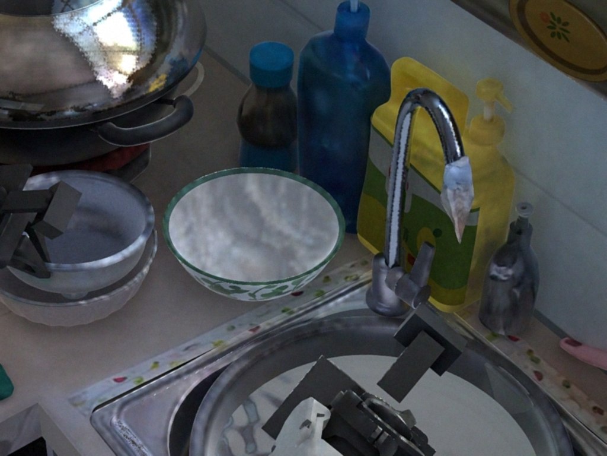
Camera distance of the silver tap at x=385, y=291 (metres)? 1.4 meters
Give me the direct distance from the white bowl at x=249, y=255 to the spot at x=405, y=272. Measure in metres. 0.2 meters
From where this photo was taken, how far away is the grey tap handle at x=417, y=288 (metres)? 1.4 meters
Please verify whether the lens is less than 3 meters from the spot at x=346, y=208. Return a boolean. true
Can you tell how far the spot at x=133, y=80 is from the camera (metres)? 1.4 meters
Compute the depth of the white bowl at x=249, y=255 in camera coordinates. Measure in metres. 1.5 meters
